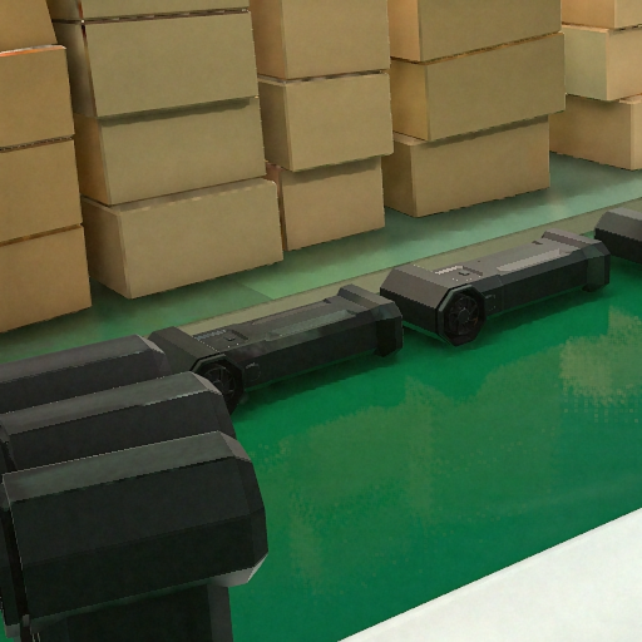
Input: Judging from the image, how far is the point at (610, 500) from the point at (615, 589) in m?
Output: ~0.100 meters
Input: Tell me how far into the scene the point at (240, 44) sits, measured from the camera. Measure in m.
Output: It's about 0.903 meters away.
Input: the camera and the point at (610, 500) less than 2 meters apart?
Output: Yes.
